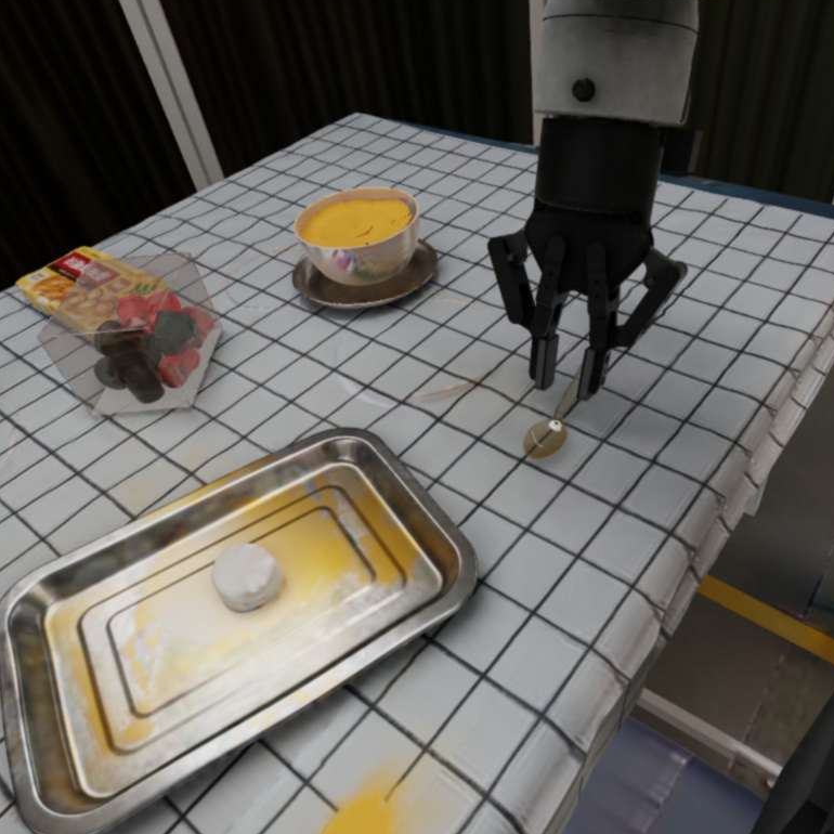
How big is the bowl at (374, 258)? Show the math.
Physical size ≈ 10.6 cm
Edge pixels: (300, 245), (418, 228)
Size in the image = sqrt((418 - 300)^2 + (245 - 228)^2) = 119 px
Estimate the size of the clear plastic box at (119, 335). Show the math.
Physical size ≈ 14.6 cm
Edge pixels: (40, 343), (221, 326)
Size in the image = sqrt((221 - 40)^2 + (343 - 326)^2) = 182 px
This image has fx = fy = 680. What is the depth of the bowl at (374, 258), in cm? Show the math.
Depth = focal length * physical size / size in the image = 680 * 10.6 / 119 = 60.6 cm
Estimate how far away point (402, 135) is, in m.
0.892
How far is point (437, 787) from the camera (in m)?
0.329
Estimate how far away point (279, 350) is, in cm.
58.8
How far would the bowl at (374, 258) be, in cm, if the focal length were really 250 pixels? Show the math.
Depth = focal length * physical size / size in the image = 250 * 10.6 / 119 = 22.3 cm
